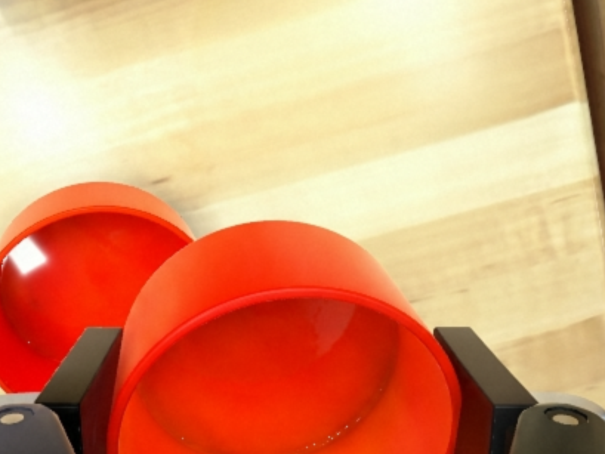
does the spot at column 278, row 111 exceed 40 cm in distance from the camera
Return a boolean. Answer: False
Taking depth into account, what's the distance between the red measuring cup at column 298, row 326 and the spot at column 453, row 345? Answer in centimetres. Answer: Around 3.3 cm, point to point.
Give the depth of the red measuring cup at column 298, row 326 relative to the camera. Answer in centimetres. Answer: I'd estimate 14.4 cm.
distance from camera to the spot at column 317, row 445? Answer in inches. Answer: Roughly 6.2 in from the viewpoint.
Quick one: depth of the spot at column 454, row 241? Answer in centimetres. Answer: The camera is 25.0 cm from the spot at column 454, row 241.
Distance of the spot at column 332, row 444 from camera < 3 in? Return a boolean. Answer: False
